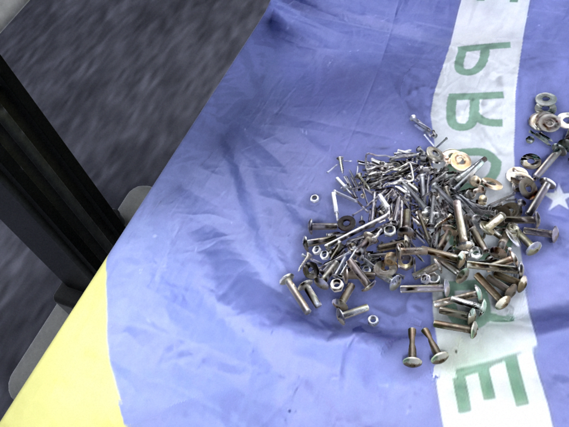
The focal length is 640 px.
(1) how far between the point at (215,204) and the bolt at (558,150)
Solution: 10.6 inches
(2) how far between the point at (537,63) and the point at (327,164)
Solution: 7.9 inches
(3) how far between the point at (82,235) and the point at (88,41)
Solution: 46.4 inches
